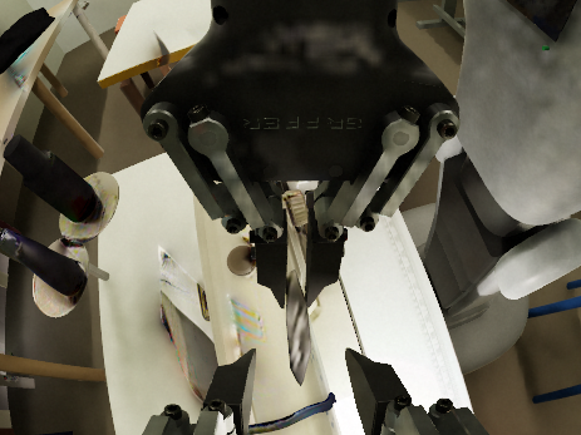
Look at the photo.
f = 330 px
What's the straight distance from the point at (464,108) over to the point at (523,211) (cm)? -> 11 centimetres
What's the distance to the point at (177,420) from the camera position (cm)? -> 8 centimetres
Please give distance of the nearly empty thread cone located at (39,258) from the point at (177,420). Report lengths in cm. -> 31 centimetres
How far apart are the pointed grey metallic blade located at (296,357) and the full thread cone located at (44,173) in real space, point to point (cm)? -> 35 centimetres
Please tell me whether the pointed grey metallic blade located at (296,357) or the point at (523,211) is farther from the camera. -> The point at (523,211)
what depth is the point at (556,265) at
Report lengths in cm. -> 27 centimetres
Depth estimate for the nearly empty thread cone located at (39,258), please. Report lengths in cm. -> 28 centimetres
